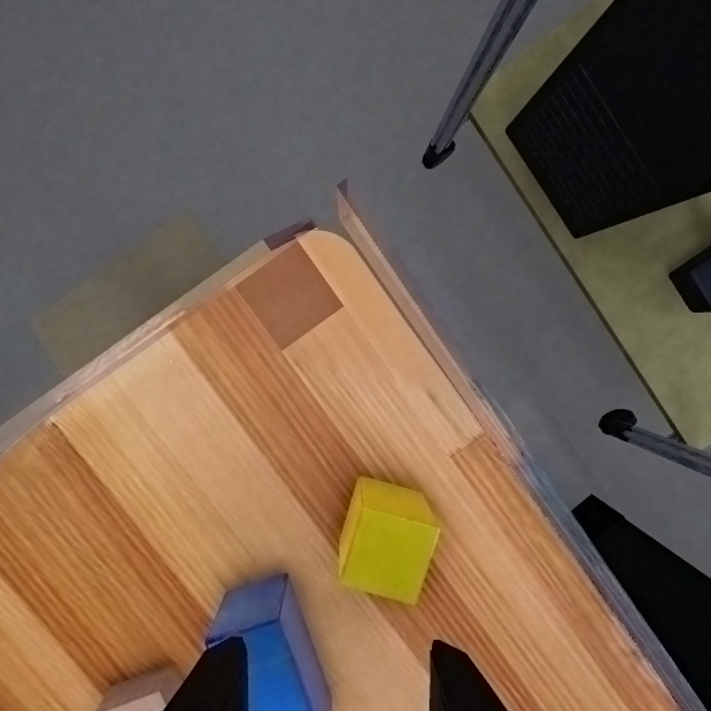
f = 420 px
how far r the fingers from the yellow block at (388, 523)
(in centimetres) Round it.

My estimate: 5cm.

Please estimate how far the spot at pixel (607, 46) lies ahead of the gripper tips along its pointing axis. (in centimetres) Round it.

That'd be 23cm.

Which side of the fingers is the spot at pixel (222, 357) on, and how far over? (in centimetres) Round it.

5cm left to line up with the spot at pixel (222, 357).

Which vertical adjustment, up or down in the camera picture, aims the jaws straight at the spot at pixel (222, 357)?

The gripper should go up.

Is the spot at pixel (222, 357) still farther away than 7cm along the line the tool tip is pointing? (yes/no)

No.

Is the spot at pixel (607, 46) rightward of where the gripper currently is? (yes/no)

Yes.

